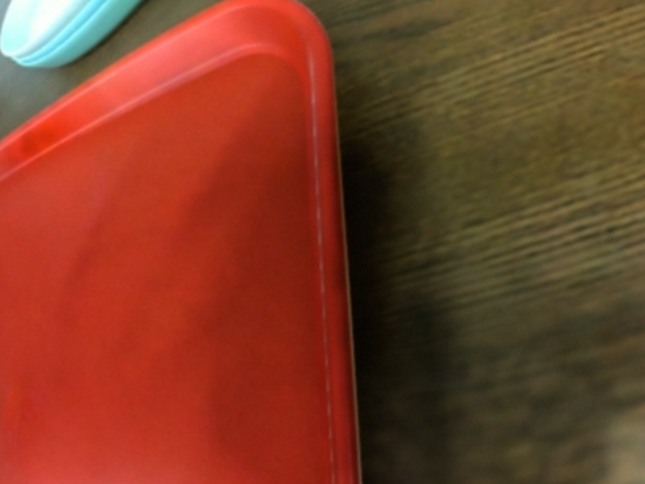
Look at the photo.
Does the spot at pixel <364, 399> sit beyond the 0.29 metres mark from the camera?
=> nope
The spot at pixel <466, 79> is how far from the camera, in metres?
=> 0.139 metres or so.
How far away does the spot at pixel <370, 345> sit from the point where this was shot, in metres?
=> That's 0.134 metres.
